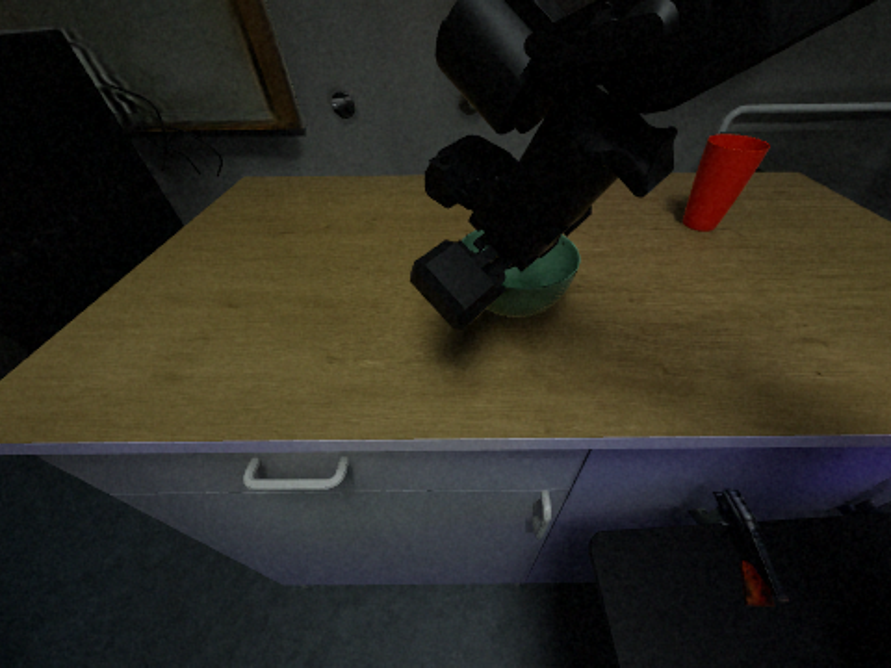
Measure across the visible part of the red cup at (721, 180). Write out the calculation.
True size ≈ 7.5 cm
Edge pixels: (698, 165), (740, 193)
Size in pixels = √((740 − 698)² + (193 − 165)²) = 50 px
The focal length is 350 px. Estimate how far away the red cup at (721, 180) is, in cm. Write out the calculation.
Depth = focal length × true size ÷ size in pixels = 350 × 7.5 ÷ 50 = 52.5 cm
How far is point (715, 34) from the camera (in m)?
0.128
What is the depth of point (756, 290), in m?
0.470
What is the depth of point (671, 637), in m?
0.335
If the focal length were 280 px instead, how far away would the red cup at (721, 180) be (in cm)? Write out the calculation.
Depth = focal length × true size ÷ size in pixels = 280 × 7.5 ÷ 50 = 42.0 cm
